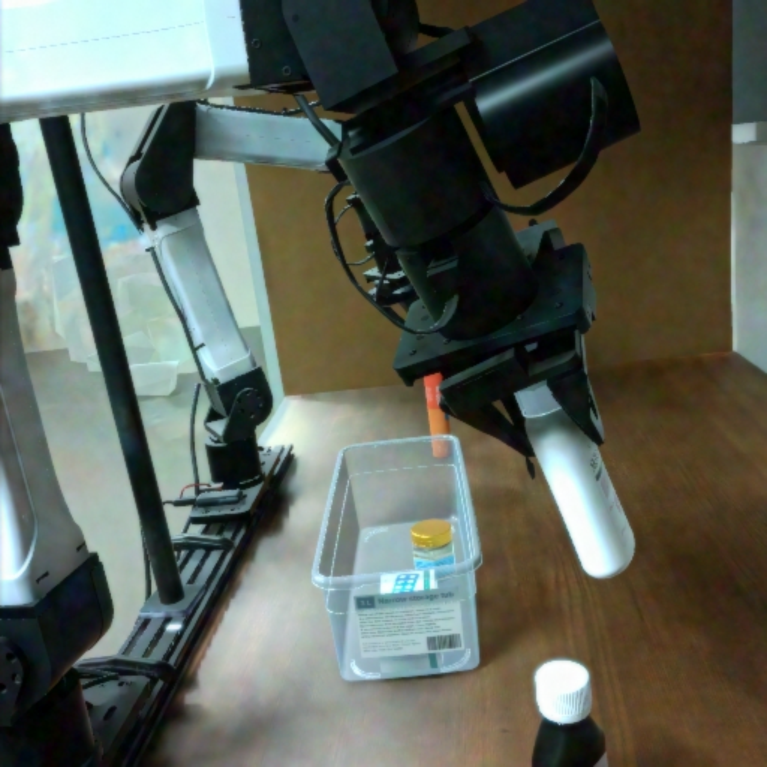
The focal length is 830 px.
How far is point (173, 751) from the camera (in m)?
0.62
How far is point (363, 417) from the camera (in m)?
1.38
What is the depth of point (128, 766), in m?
0.60
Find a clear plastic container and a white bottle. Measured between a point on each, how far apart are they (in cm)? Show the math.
Clear plastic container: pixel (394, 487), depth: about 94.1 cm
White bottle: pixel (555, 451), depth: about 44.7 cm
Offset across the image: about 11.3 cm
Depth offset = 94.1 - 44.7 = 49.4 cm
Distance = sqrt(offset across the image^2 + depth offset^2) = sqrt(11.3^2 + 49.4^2) = 50.7 cm
